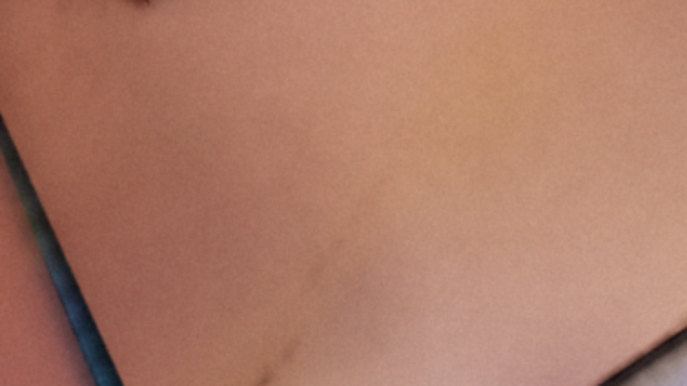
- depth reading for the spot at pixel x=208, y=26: 256 millimeters
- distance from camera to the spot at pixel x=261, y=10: 259 millimeters
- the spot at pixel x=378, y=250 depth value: 202 millimeters
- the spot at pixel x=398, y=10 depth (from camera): 254 millimeters
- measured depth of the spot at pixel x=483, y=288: 193 millimeters
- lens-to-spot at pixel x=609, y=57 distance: 235 millimeters
